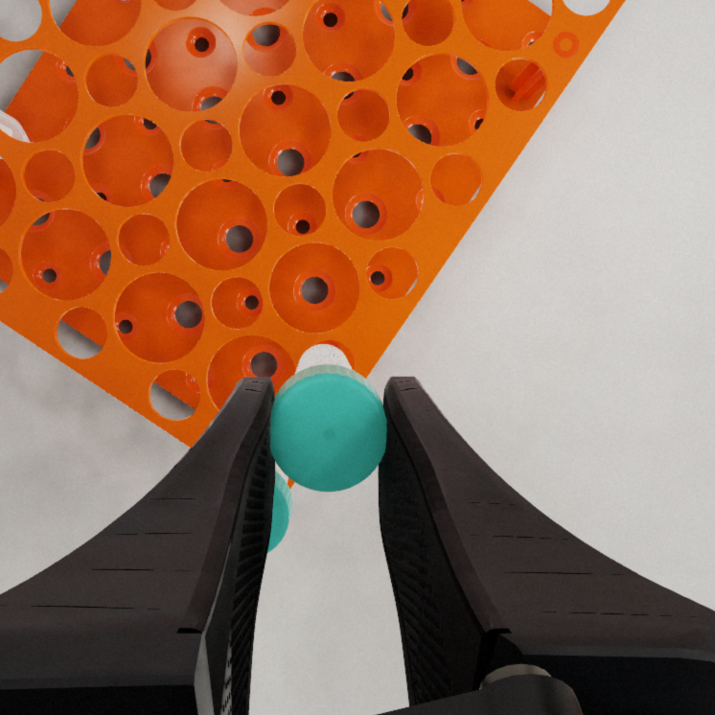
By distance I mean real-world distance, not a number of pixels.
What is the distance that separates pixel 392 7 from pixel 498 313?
0.411ft

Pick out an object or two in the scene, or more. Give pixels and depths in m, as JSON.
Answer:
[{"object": "orange test tube rack", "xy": [146, 256], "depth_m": 0.252}]

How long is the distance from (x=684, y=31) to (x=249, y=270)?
0.677ft

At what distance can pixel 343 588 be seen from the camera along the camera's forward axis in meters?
0.28

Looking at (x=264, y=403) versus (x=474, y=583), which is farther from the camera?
(x=264, y=403)

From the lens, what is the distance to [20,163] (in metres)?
0.20

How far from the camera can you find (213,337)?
21.0 centimetres

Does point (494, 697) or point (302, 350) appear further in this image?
point (302, 350)

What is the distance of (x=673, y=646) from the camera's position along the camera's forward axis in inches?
2.09

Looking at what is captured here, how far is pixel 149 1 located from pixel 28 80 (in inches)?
3.02

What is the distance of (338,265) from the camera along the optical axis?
0.26m

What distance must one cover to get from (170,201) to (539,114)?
12.2cm

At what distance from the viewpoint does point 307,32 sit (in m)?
0.25

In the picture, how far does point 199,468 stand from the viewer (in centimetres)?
8.6

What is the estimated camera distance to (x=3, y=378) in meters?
0.26

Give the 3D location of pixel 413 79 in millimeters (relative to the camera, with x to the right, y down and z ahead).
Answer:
(22, -110, 255)

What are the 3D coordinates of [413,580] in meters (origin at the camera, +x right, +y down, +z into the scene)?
(0.008, 0.031, 0.091)

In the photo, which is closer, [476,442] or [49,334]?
[49,334]
